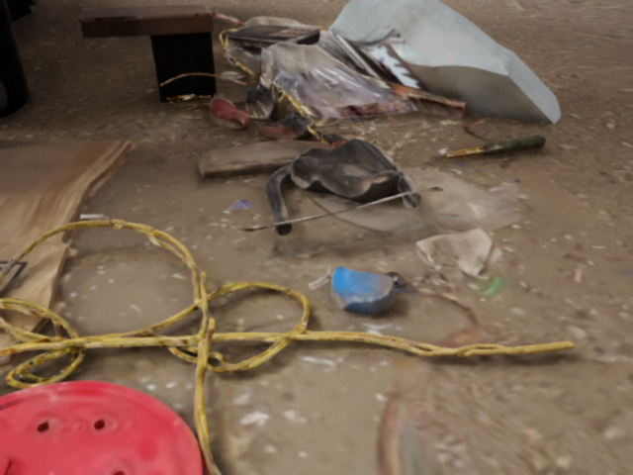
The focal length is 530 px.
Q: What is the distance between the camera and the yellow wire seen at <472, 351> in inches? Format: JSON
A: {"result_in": 10.7}
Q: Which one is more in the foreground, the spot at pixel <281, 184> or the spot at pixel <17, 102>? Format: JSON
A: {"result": "spot at pixel <281, 184>"}
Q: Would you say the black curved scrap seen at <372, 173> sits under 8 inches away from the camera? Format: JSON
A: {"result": false}
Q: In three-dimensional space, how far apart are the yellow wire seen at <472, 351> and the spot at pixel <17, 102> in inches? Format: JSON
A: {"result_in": 19.0}
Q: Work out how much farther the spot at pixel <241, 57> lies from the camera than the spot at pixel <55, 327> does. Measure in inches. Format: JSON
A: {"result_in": 14.4}
